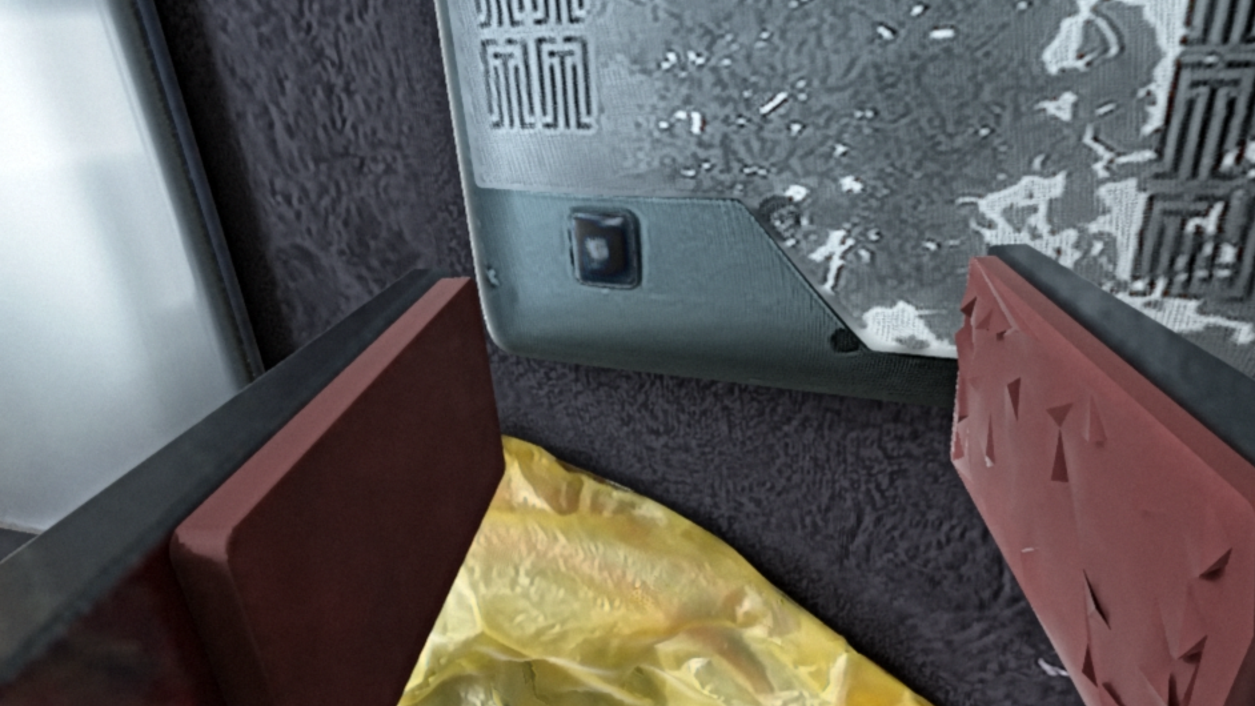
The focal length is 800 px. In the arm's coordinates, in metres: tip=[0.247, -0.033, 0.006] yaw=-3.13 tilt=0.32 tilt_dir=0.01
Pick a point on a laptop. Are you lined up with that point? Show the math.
Laptop: pixel (686, 280)
Spot straight below the gripper: (844, 211)
Error right in the picture ≈ -0.030 m
Error up in the picture ≈ -0.015 m
Picture right, in the arm's axes = (cos(yaw), sin(yaw)) = (cos(-3.13), sin(-3.13)) = (-1.000, -0.012)
Picture up, in the arm's axes = (-sin(yaw), cos(yaw)) = (0.012, -1.000)
Move = error right × picture right + error up × picture up = -0.030 × (-1.000, -0.012) + (-0.015) × (0.012, -1.000) = (0.030, 0.015) m
Goal = tip + move = (0.247, -0.033) + (0.030, 0.015) = (0.277, -0.018) m
Distance to move = √(0.030² + 0.015²) = 0.034 m
Lined up (within 0.02 m)? 0.034 ≥ 0.02, so no
